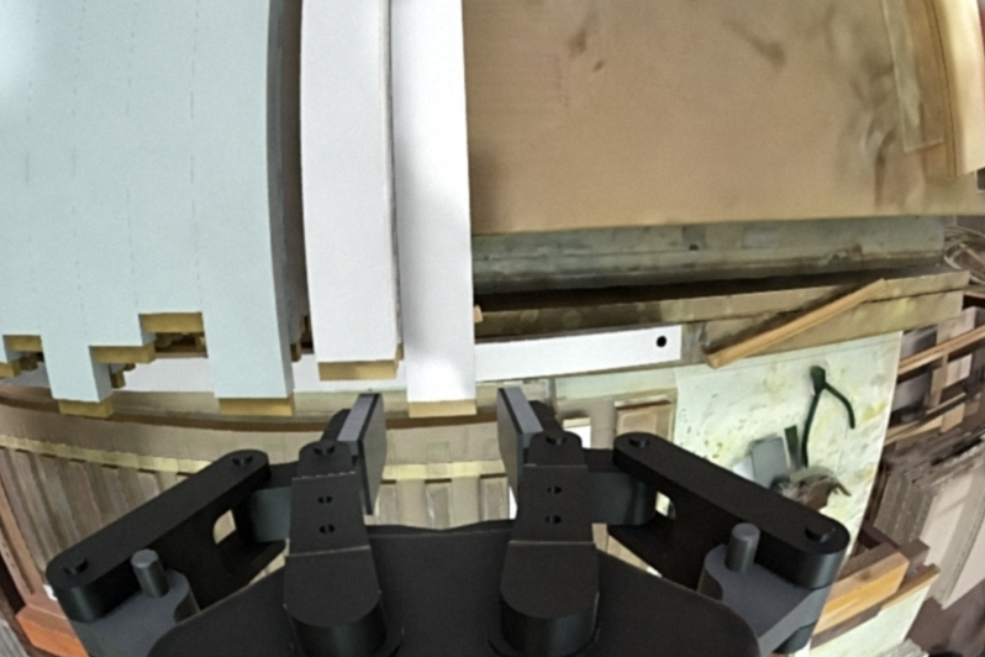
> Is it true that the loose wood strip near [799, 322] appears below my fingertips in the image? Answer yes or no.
No.
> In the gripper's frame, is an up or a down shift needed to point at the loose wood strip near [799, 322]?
down
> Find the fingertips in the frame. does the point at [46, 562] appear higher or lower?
Lower.
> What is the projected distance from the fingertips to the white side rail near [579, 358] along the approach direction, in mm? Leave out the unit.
142
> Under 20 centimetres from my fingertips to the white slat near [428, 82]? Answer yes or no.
Yes.
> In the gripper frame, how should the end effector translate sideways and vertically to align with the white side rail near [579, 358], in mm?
right by 84, down by 23
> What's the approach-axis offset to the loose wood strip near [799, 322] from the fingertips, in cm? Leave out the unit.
15.7
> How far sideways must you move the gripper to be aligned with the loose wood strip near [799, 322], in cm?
right by 26.6
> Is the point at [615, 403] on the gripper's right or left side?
right
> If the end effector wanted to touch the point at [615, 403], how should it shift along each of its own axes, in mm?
right by 145, down by 91, forward by 234
